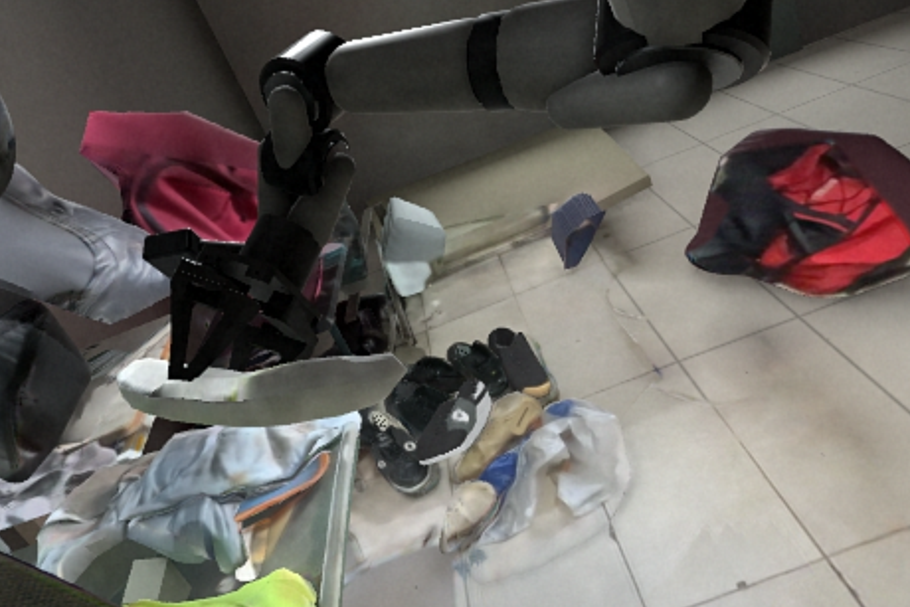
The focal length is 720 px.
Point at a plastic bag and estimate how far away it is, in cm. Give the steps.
Location: (548, 471)
Edge pixels: (467, 565), (620, 425)
Apparent span = sqrt((620 - 467)^2 + (565 - 425)^2) = 207 px
True span: about 42.1 cm
Distance from the camera = focal length * true span / apparent span = 720 * 42.1 / 207 = 146.4 cm
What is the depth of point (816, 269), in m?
1.713
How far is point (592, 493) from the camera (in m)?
1.434
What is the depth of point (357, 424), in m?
0.732
